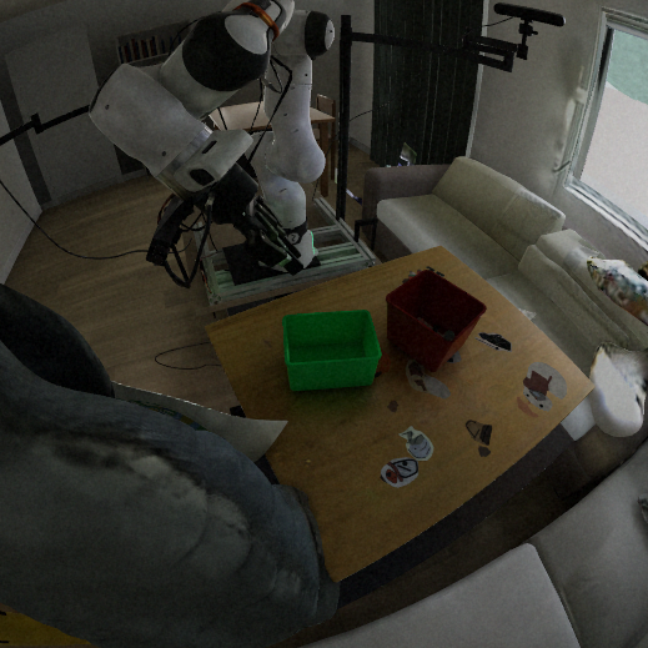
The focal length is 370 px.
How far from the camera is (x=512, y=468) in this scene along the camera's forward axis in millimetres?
994

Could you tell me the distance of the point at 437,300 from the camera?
65.7 cm

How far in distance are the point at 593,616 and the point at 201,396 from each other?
182.3 centimetres

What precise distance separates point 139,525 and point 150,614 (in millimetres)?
115

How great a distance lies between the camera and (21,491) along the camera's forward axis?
0.389 ft

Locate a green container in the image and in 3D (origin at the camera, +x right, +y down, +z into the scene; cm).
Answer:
(340, 335), at (2.8, 1.9, 62.6)

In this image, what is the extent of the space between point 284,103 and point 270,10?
37.3cm

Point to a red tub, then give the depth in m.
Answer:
(420, 291), 0.664 m

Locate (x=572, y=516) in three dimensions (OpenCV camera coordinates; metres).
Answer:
(0.818, 0.579, 0.868)

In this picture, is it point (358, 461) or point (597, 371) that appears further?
point (597, 371)

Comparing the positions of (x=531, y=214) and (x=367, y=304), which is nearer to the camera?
(x=367, y=304)

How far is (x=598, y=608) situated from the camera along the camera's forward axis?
24.86 inches

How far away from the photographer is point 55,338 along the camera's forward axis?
173 millimetres

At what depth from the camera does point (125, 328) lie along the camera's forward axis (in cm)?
197.6

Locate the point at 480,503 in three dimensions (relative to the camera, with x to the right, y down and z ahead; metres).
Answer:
(0.474, 0.513, 0.919)

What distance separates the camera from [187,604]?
213mm

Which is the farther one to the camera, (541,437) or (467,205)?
(467,205)

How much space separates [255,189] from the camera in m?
0.42

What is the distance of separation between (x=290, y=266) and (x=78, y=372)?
35.1 cm
